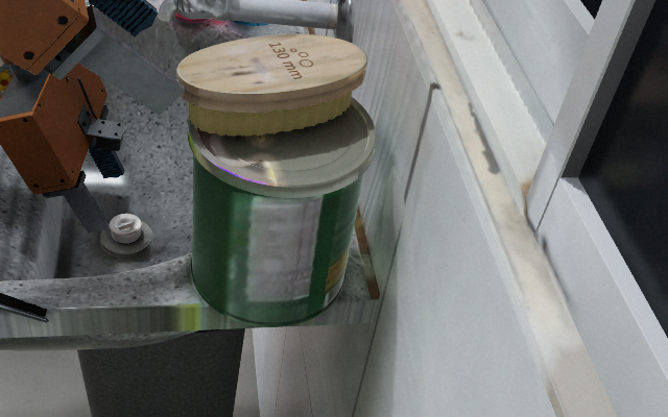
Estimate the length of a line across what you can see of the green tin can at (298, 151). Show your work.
True span ~ 12.3 cm
Edges: (201, 164), (375, 141)
Apparent span = sqrt((375 - 201)**2 + (164 - 141)**2) = 176 px
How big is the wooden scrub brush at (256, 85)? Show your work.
True span ~ 12.8 cm
Edges: (182, 98), (366, 68)
Apparent span = sqrt((366 - 182)**2 + (98 - 68)**2) = 186 px
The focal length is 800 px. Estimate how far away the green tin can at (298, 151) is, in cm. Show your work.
Distance = focal length * true span / apparent span = 800 * 12.3 / 176 = 55.9 cm
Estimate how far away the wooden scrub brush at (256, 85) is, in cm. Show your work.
Distance = focal length * true span / apparent span = 800 * 12.8 / 186 = 55.1 cm
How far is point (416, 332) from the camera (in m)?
0.55
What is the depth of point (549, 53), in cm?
42.8
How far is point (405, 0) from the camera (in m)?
0.59
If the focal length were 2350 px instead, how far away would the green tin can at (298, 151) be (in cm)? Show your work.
Distance = focal length * true span / apparent span = 2350 * 12.3 / 176 = 164.2 cm
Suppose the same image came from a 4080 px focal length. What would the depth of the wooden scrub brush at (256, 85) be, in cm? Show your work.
Distance = focal length * true span / apparent span = 4080 * 12.8 / 186 = 280.8 cm
